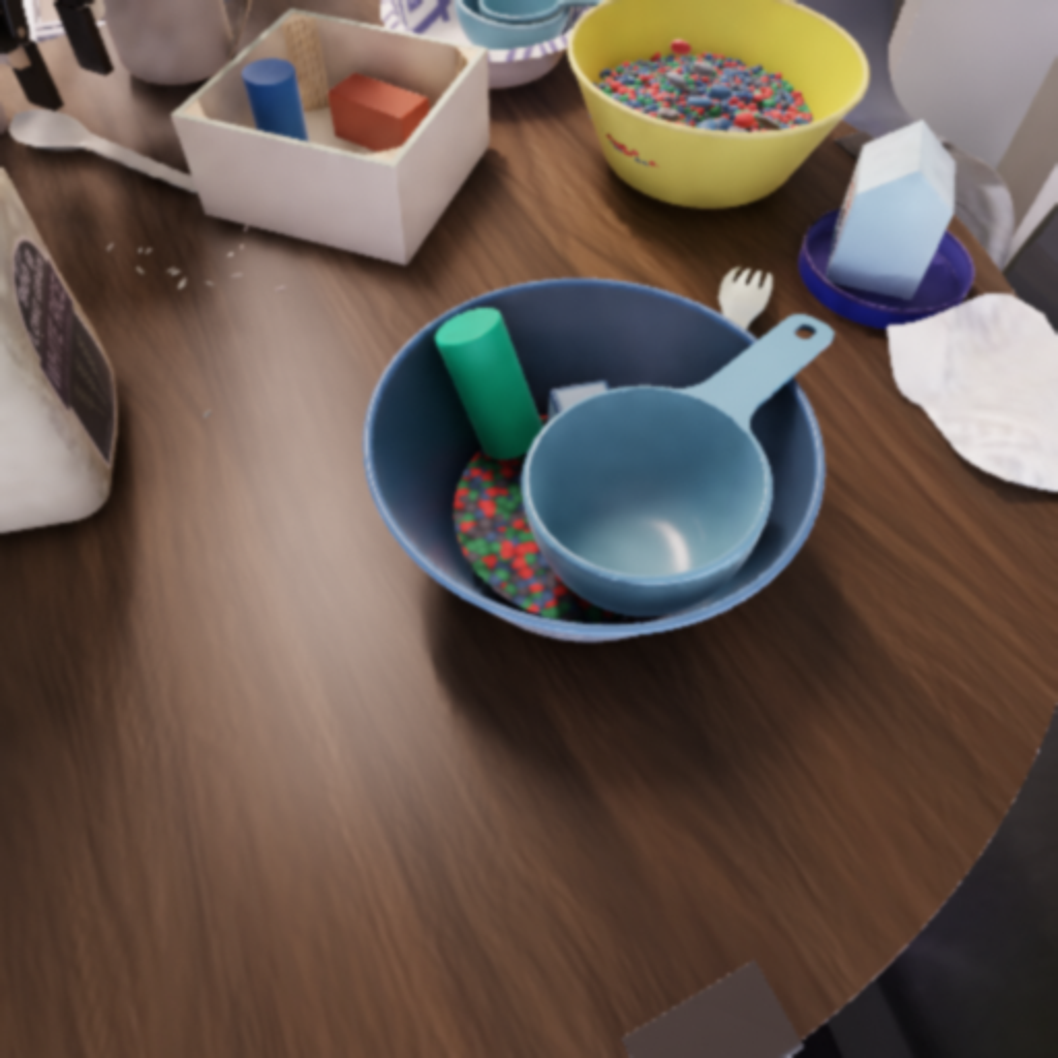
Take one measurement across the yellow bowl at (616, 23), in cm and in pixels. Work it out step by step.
True span ≈ 14.9 cm
Edge pixels: (586, 104), (857, 104)
Span in the image = 857 - 586 = 271 px
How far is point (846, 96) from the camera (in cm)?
48.0
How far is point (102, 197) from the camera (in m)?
0.494
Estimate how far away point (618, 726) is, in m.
0.314
